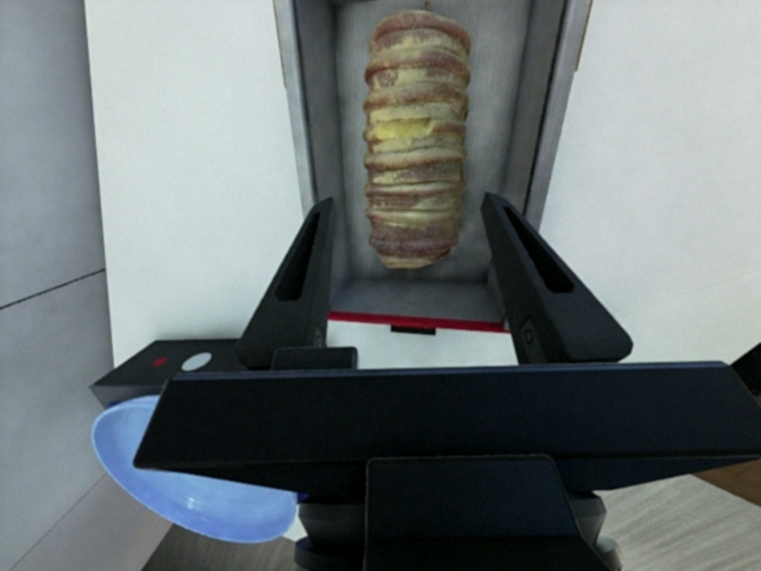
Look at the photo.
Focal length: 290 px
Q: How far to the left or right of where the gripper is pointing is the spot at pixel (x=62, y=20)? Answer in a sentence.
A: The left-right offset of the spot at pixel (x=62, y=20) with respect to the end effector is 23.8 cm to the left.
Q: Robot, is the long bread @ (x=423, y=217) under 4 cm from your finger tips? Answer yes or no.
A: No.
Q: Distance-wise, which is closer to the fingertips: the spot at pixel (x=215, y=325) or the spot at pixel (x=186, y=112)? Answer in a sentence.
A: Of the spot at pixel (x=215, y=325) and the spot at pixel (x=186, y=112), the fingers are closer to the spot at pixel (x=186, y=112).
